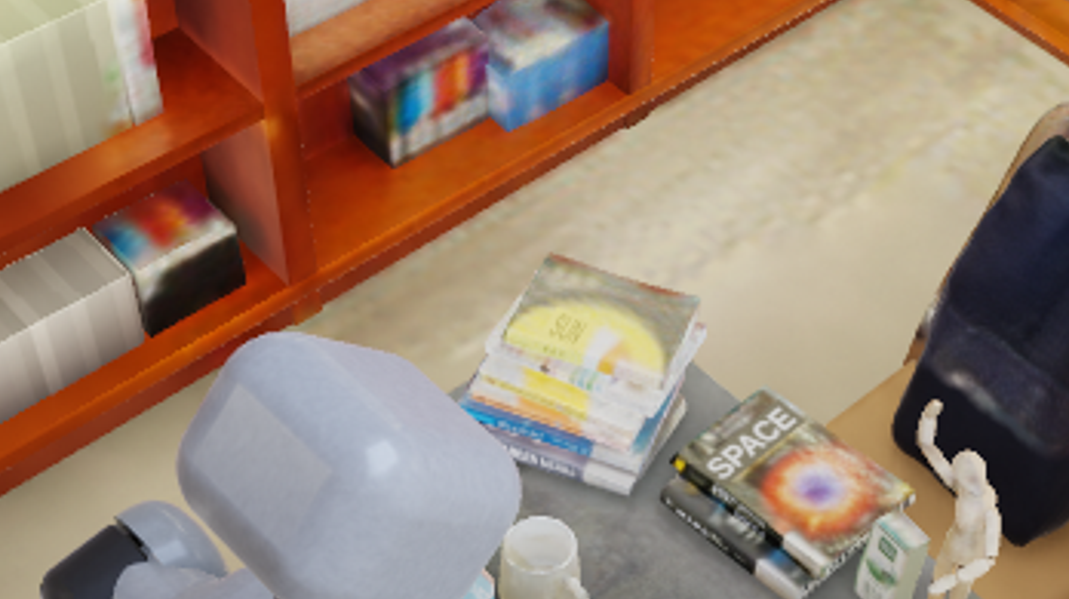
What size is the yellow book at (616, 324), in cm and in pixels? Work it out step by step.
Real span ≈ 20.7 cm
Edges: (522, 296), (684, 345)
Apparent span = sqrt((684 - 522)^2 + (345 - 296)^2) = 169 px
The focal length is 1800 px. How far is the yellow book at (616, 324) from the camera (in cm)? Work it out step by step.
Depth = focal length * real span / apparent span = 1800 * 20.7 / 169 = 220.5 cm
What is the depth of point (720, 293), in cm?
341.6
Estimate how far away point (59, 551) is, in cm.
298.4
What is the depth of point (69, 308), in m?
2.961
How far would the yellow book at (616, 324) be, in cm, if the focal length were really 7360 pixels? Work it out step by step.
Depth = focal length * real span / apparent span = 7360 * 20.7 / 169 = 901.5 cm
